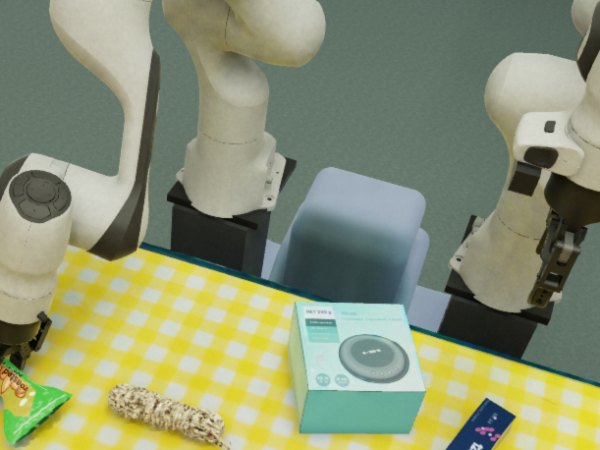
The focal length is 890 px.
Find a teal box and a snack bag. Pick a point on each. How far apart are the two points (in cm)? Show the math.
Teal box: pixel (335, 362), depth ≈ 120.2 cm
Snack bag: pixel (28, 410), depth ≈ 117.7 cm
Difference in the image plane ≈ 41.4 cm
Depth difference = 120.2 - 117.7 = 2.5 cm
Total distance = sqrt(difference in the image plane^2 + depth difference^2) = sqrt(41.4^2 + 2.5^2) = 41.5 cm
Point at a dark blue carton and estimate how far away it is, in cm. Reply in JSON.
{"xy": [484, 438], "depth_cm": 121.0}
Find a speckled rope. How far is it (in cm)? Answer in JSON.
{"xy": [131, 400], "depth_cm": 120.2}
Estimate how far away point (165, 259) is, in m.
1.46
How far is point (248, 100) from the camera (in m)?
1.38
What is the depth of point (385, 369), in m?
1.20
